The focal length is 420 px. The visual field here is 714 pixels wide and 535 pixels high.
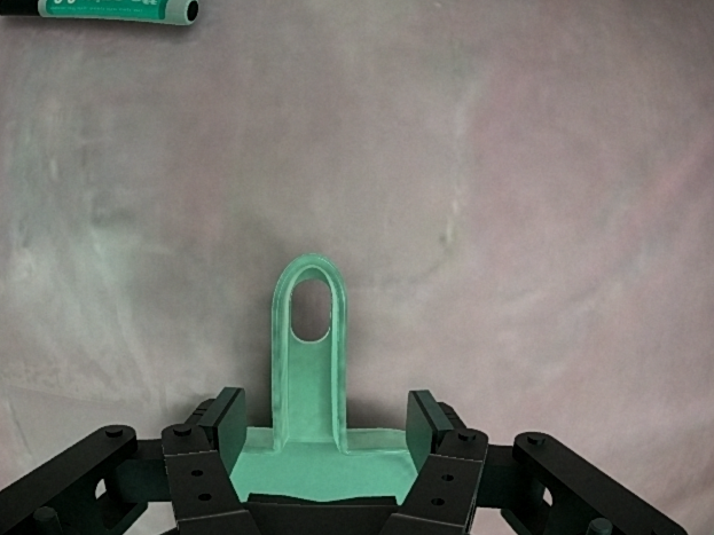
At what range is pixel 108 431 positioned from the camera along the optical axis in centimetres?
8.8

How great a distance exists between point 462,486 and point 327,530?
27 millimetres

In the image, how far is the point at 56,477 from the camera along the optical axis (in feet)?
0.213

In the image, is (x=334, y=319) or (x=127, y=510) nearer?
(x=127, y=510)

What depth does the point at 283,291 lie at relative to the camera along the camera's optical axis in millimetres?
140

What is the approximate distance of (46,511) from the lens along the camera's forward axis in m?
0.053

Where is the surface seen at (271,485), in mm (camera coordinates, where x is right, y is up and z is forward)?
(-42, -111, 187)

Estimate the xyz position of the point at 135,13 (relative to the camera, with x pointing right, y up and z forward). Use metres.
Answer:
(-0.108, 0.127, 0.158)

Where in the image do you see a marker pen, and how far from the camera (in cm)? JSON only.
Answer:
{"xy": [183, 13], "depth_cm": 15.9}

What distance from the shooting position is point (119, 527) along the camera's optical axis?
7.8cm

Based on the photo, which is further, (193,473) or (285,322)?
(285,322)

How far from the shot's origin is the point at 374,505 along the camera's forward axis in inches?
2.92

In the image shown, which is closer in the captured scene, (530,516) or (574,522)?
(574,522)

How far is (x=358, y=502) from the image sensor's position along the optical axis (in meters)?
0.076

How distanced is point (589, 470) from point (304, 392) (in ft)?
0.372

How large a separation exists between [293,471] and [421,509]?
143mm

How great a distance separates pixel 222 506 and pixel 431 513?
0.119 feet

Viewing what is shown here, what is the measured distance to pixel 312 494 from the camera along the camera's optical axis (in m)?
0.189
